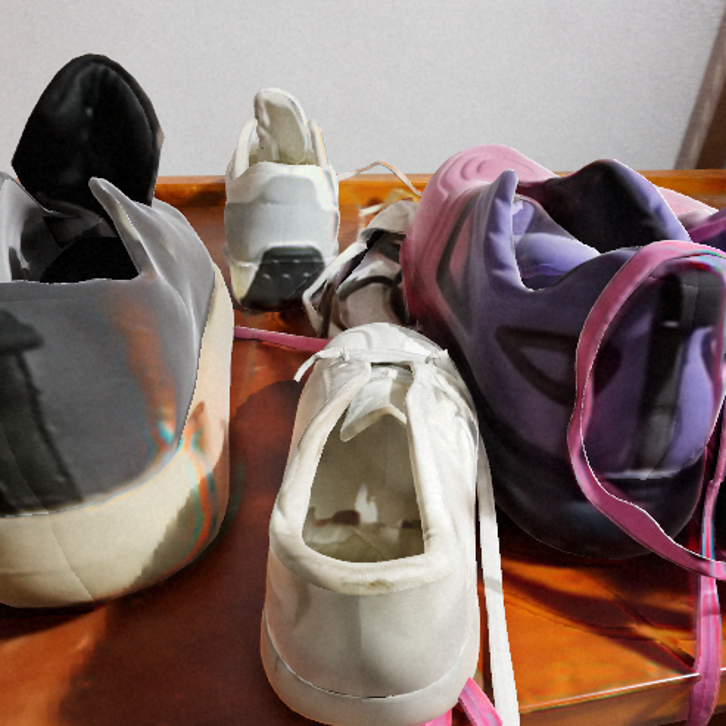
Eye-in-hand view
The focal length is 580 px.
From the camera's point of view, is the grey black sneaker at (40, 365) more than 40 centimetres away?
no
At what distance from the camera does the white sneaker at (363, 522) appear (cm)? Roughly is fine.
20 centimetres
i need the depth for the pink purple sneaker at (555, 345)
(Unit: cm) Roughly is fine.
20 centimetres
I'm trying to figure out if the spot at pixel (120, 542) or the spot at pixel (267, 121) is closer to the camera. Which?
the spot at pixel (120, 542)
Where along the depth axis is the spot at pixel (190, 177), counting from the camera (cm)? Roughly is fine.
54 centimetres
Nearer to camera: the spot at pixel (623, 102), or the spot at pixel (43, 53)?
the spot at pixel (43, 53)
Please tell me the depth of the spot at pixel (351, 186) as seen from the camera. (Unit: cm) Roughly is fine.
54 centimetres
So how far away from us is the spot at pixel (11, 607) in this picture (cm)? Roughly is fine.
20 centimetres
